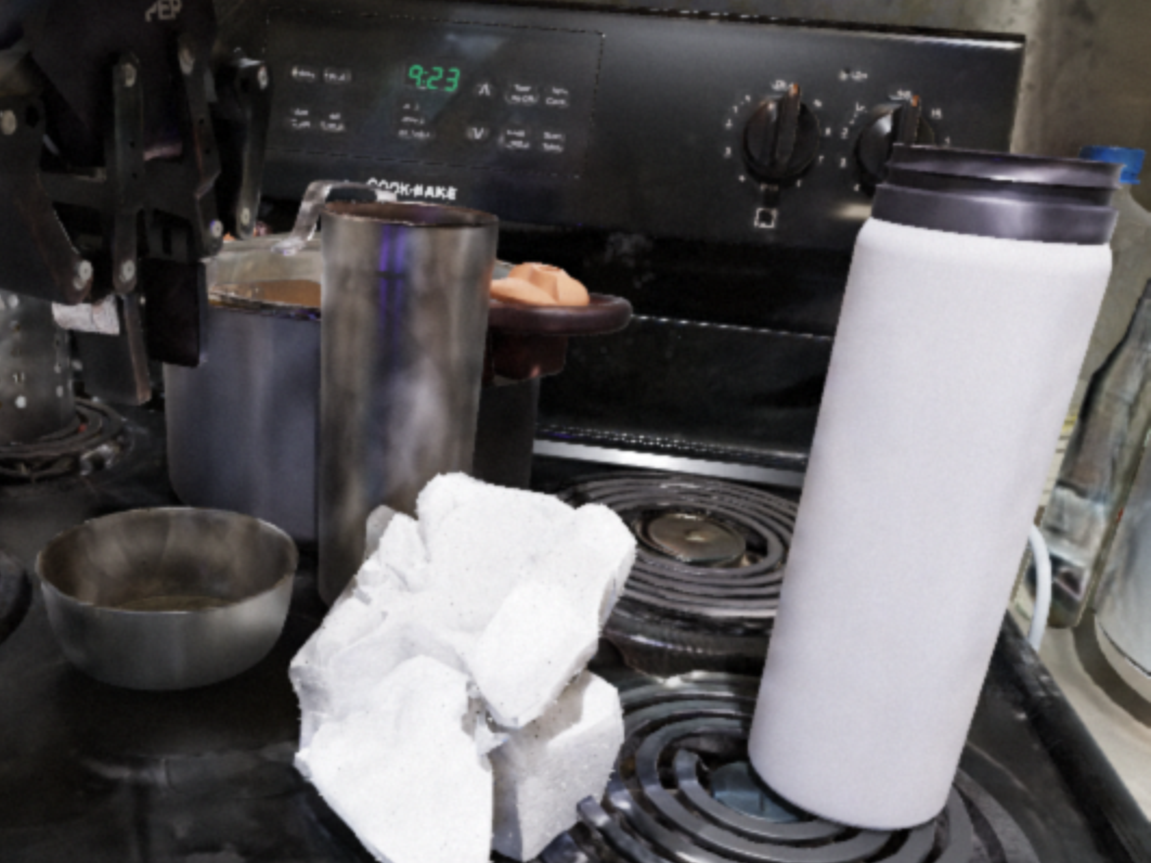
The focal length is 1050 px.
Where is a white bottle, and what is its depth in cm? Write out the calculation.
Location: (922, 456)
Opposite edges: (856, 828), (1006, 151)
Size in the image = √((1006 − 856)² + (828 − 151)²) = 693 px
Real size ≈ 21.6 cm
Depth = focal length × real size / size in the image = 1050 × 21.6 / 693 = 32.7 cm
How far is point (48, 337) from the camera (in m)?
0.645
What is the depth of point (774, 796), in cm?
38.4
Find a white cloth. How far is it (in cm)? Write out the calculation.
Location: (454, 701)
Opposite edges: (377, 857), (568, 505)
Size in the image = √((568 − 377)² + (857 − 505)²) = 400 px
Real size ≈ 14.6 cm
Depth = focal length × real size / size in the image = 1050 × 14.6 / 400 = 38.3 cm
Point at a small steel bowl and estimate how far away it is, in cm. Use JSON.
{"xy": [163, 584], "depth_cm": 51.6}
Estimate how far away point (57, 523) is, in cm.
58.6
